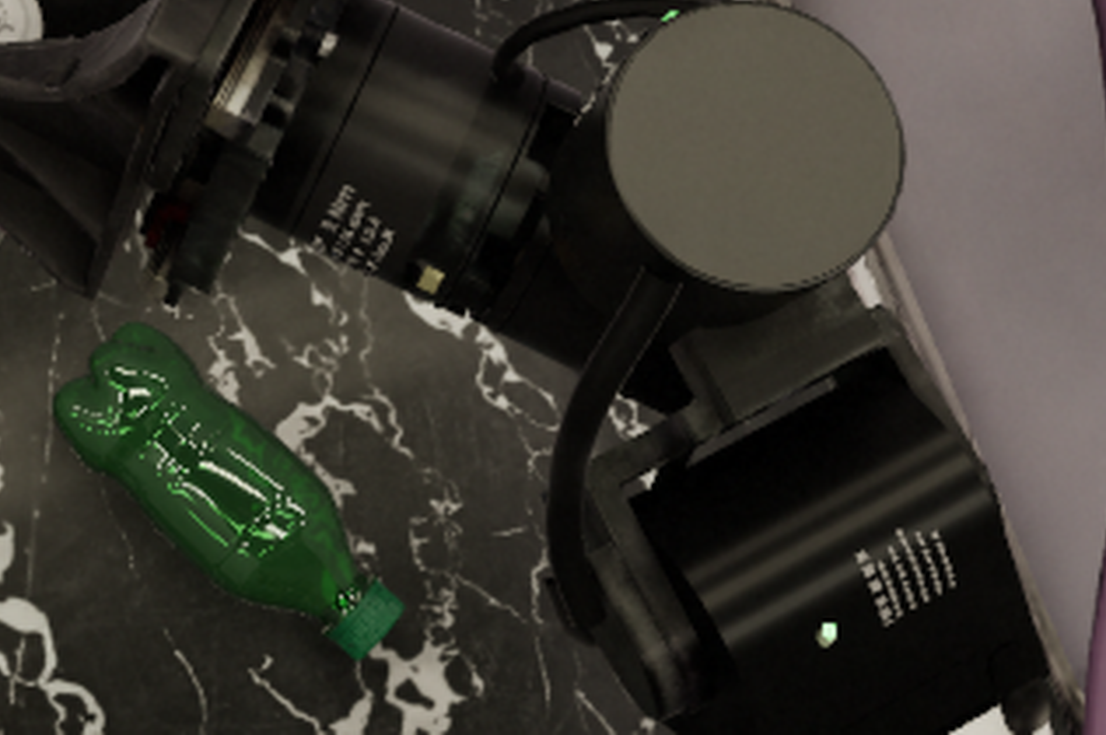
Measured end to end, the green plastic bottle at <260, 519> is approximately 0.147 m.
The width across the green plastic bottle at <260, 519> works out to 0.060 m.
